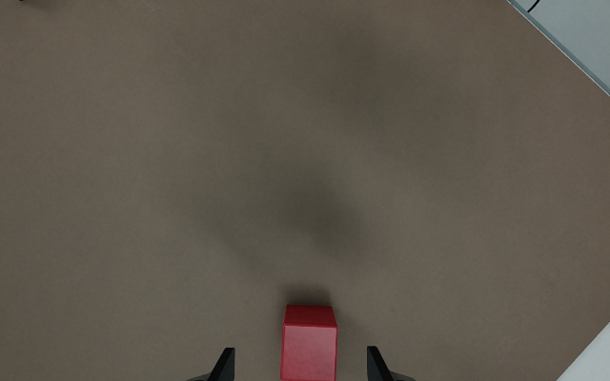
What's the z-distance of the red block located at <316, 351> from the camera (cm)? I'd say 23.4 centimetres.
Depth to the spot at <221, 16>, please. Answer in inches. Looks like 12.2 inches.
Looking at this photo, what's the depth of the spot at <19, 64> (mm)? Roughly 303 millimetres from the viewpoint.
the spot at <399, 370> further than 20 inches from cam nope
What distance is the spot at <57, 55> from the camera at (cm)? Depth: 30.4 centimetres.
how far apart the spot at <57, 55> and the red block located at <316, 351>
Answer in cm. Roughly 42.6 centimetres.
